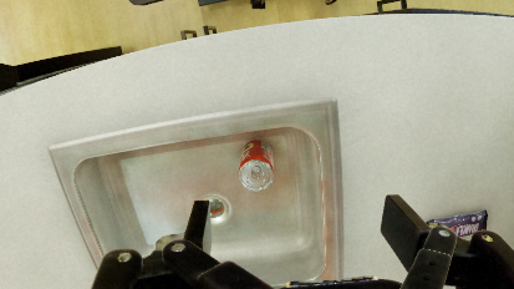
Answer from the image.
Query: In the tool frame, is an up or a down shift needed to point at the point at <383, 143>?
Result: down
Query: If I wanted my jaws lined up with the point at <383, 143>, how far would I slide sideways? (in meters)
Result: 0.197 meters right
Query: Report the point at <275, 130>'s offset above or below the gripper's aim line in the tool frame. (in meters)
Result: 0.067 meters down
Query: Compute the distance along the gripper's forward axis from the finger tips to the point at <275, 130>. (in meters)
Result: about 0.434 meters
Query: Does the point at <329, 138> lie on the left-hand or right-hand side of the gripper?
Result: right
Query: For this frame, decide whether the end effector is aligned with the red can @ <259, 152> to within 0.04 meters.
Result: no
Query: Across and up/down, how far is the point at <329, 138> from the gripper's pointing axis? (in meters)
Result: 0.108 meters right / 0.050 meters down
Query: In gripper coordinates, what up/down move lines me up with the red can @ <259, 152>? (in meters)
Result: 0.088 meters down
